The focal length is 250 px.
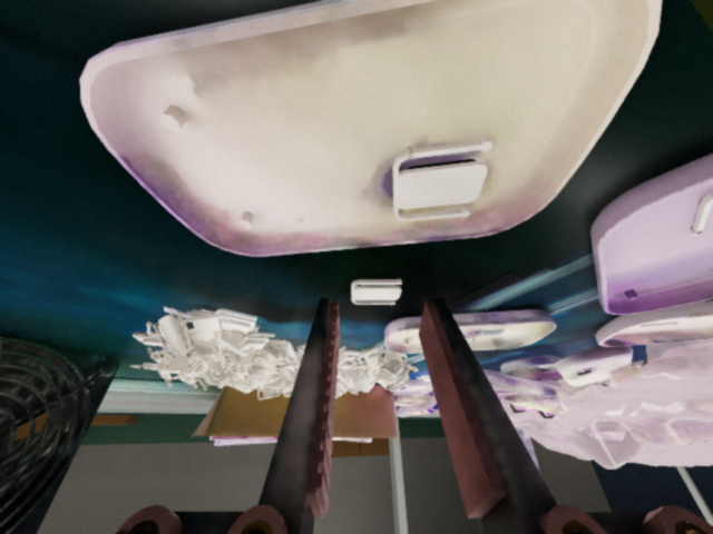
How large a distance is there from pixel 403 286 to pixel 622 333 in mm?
154

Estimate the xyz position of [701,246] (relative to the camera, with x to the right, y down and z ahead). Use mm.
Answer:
(112, -7, 80)

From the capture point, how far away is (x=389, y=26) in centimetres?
3.6

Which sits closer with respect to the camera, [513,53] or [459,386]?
[513,53]

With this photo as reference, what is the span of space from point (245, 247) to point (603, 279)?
0.118 m

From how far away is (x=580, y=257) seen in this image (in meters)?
0.088

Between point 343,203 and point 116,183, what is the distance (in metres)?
0.056

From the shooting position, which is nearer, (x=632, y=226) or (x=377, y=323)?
(x=632, y=226)

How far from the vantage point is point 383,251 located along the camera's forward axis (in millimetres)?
85

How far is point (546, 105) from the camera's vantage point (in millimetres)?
45

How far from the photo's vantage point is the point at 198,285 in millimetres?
103

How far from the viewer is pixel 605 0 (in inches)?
1.31

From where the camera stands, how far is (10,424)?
0.459ft

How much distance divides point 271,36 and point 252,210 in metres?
0.038

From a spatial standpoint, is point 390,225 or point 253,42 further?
point 390,225

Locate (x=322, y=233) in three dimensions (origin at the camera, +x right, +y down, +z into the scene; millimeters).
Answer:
(-10, -10, 71)

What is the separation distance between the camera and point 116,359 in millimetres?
201

